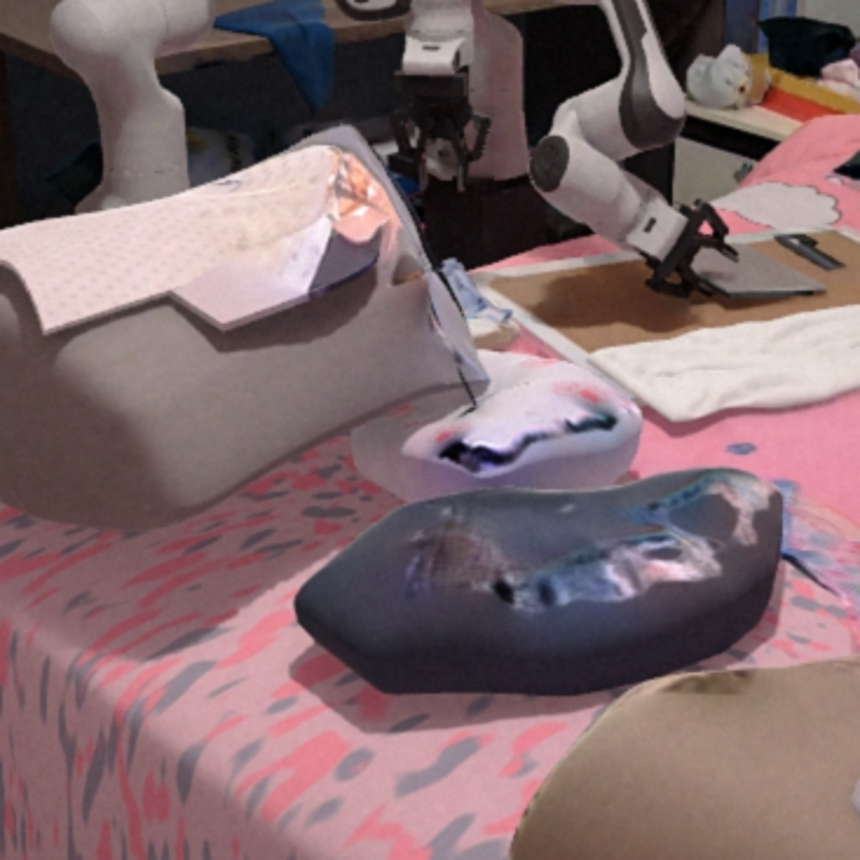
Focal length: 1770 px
How long is the dark gray cloth at pixel <685, 596> please? Round it.
=> Looks like 0.4m.
Which is further into the scene, the long white cloth at pixel <849, 355> or the gray bag at pixel <172, 415>?
=> The long white cloth lies farther out.
Distance, the dark gray cloth at pixel <685, 596> to the gray bag at pixel <172, 415>? Round it.
=> My estimate is 0.5m.
